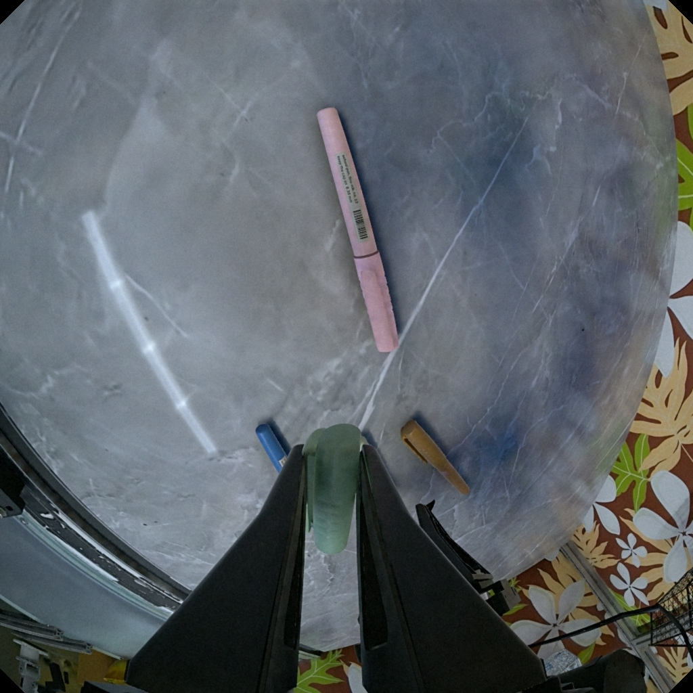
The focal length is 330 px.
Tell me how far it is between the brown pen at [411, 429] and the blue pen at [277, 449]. 9.2 cm
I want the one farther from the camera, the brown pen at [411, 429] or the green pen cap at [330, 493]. the brown pen
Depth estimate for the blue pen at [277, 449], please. 20.0 cm
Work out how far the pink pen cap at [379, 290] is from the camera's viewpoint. 16.1 cm
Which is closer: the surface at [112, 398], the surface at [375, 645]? the surface at [375, 645]
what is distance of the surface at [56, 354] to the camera 14.3 cm
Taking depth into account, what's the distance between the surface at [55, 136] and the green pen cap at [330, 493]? 21.1 cm
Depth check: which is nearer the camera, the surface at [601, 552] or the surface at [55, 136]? the surface at [55, 136]
